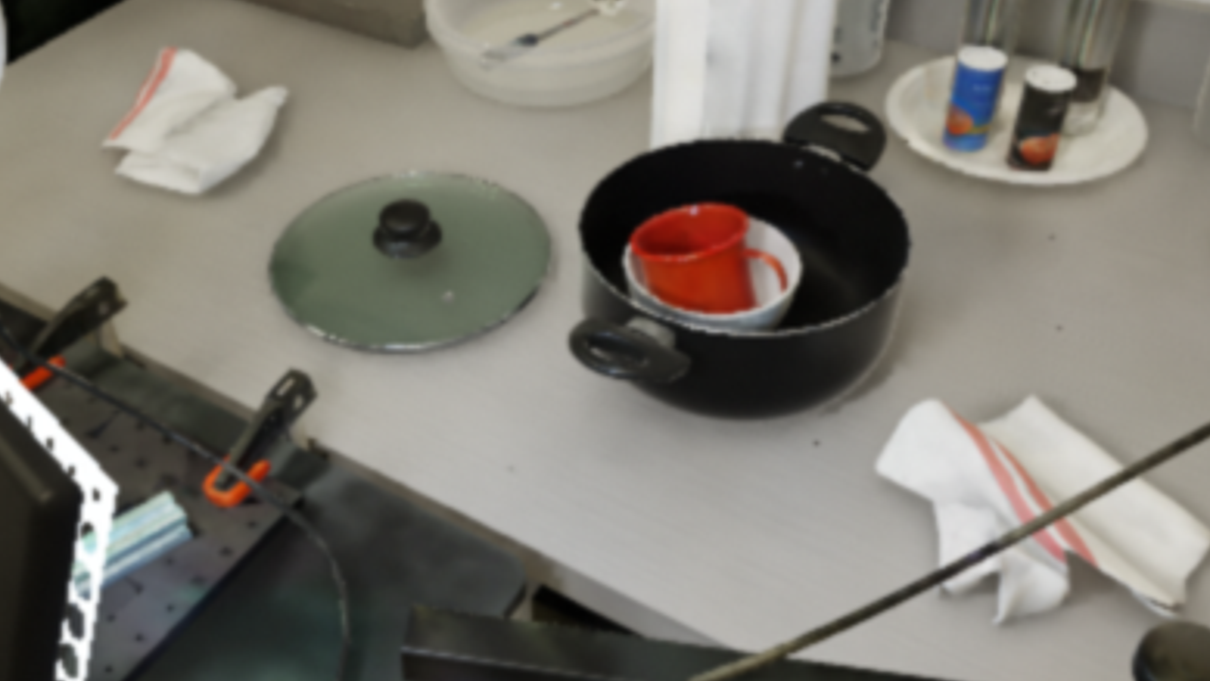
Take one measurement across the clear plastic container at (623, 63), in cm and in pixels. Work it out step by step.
Actual size ≈ 20.2 cm
Opposite edges: (448, 61), (643, 71)
Size in the image = sqrt((643 - 448)^2 + (71 - 61)^2) = 195 px
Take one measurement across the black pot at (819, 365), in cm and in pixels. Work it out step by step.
Actual size ≈ 25.5 cm
Opposite edges: (582, 315), (911, 233)
Size in the image = sqrt((911 - 582)^2 + (315 - 233)^2) = 339 px
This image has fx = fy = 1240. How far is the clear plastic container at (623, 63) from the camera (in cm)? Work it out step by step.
Depth = focal length * actual size / size in the image = 1240 * 20.2 / 195 = 128.5 cm
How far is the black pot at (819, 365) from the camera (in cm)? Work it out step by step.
Depth = focal length * actual size / size in the image = 1240 * 25.5 / 339 = 93.3 cm
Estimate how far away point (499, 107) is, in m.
1.28
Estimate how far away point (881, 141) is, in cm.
100.3
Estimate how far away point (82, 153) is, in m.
1.27
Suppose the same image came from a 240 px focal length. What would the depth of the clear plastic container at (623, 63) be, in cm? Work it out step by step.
Depth = focal length * actual size / size in the image = 240 * 20.2 / 195 = 24.9 cm
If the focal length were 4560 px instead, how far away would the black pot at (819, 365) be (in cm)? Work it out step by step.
Depth = focal length * actual size / size in the image = 4560 * 25.5 / 339 = 343.0 cm
